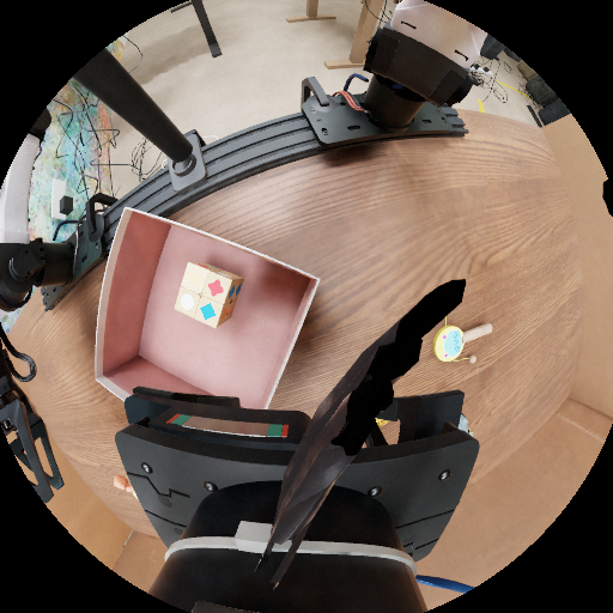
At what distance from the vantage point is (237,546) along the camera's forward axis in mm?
19

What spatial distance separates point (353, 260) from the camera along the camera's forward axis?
9.78 inches

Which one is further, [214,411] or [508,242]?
[508,242]

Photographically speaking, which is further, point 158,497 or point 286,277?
point 286,277

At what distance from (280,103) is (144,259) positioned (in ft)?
4.039

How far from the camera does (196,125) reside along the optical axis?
86.2 cm

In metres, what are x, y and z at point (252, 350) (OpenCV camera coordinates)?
(-0.064, 0.051, 0.257)

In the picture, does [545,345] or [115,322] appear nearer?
[115,322]

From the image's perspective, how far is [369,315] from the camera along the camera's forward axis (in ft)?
0.846

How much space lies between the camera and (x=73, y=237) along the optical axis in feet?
0.642

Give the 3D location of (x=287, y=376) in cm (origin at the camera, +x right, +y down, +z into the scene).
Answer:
(-2.3, 8.5, 26.5)

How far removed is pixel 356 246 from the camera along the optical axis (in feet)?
0.808

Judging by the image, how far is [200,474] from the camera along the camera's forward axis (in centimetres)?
3.9

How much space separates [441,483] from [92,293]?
16.78 inches

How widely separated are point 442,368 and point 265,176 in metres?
0.342

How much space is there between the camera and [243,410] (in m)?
0.064

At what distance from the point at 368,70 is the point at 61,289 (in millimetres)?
494
